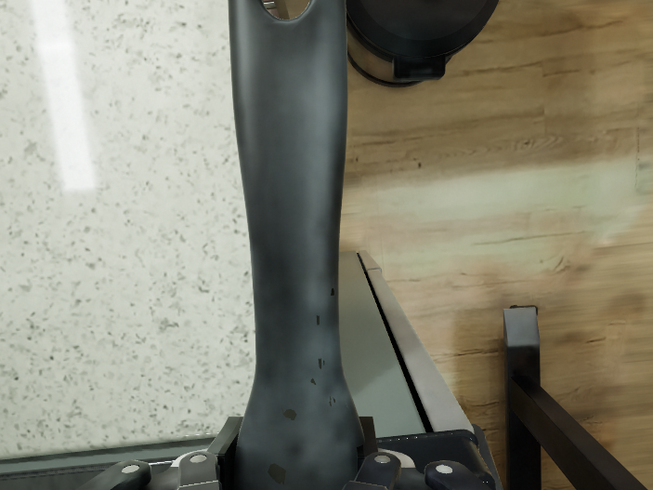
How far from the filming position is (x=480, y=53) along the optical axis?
108.2 cm

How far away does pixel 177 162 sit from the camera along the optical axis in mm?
266

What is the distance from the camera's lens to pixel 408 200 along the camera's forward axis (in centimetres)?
112.6

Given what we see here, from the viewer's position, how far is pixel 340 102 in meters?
0.119

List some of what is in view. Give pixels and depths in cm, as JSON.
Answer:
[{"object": "black frying pan", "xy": [293, 345], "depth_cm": 14.6}]

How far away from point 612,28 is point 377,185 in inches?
26.04

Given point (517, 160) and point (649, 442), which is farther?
point (649, 442)

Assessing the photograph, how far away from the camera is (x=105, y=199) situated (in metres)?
0.269

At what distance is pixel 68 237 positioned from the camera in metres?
0.272

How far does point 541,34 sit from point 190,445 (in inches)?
45.83

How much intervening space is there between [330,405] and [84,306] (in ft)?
0.631

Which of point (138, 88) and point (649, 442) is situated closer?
point (138, 88)

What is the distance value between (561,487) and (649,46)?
113.5 centimetres

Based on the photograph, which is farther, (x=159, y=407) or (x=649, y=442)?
(x=649, y=442)

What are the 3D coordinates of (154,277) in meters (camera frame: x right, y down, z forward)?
(-0.103, 0.019, 0.274)

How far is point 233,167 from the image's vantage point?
26.5 cm

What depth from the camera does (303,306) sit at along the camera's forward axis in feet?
0.455

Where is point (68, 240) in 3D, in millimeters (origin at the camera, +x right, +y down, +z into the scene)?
(-153, -3, 273)
